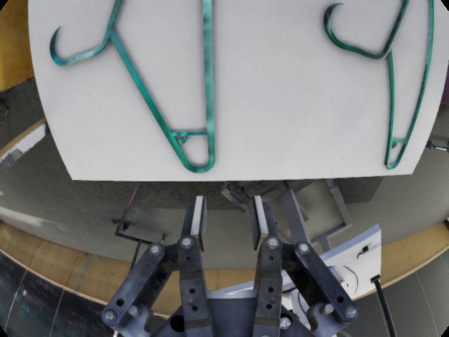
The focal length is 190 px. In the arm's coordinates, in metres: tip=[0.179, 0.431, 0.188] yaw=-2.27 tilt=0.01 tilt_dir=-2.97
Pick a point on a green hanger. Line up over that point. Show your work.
Green hanger: at (210, 98)
Where the gripper would land: (226, 134)
Offset right in the image: about -0.019 m
Offset up in the image: about 0.051 m
Image right, in the arm's axes = (cos(yaw), sin(yaw)) = (cos(-2.27), sin(-2.27)) = (-0.644, -0.765)
Image up, in the arm's axes = (-sin(yaw), cos(yaw)) = (0.765, -0.644)
Move = offset right * image right + offset up * image up = -0.019 * (-0.644, -0.765) + 0.051 * (0.765, -0.644) = (0.051, -0.018) m
Goal = tip + move = (0.179, 0.431) + (0.051, -0.018) = (0.230, 0.413) m
Length of the move = sqrt(0.051^2 + (-0.018)^2) = 0.054 m
Lined up already (within 0.02 m)? 0.054 >= 0.02, so no
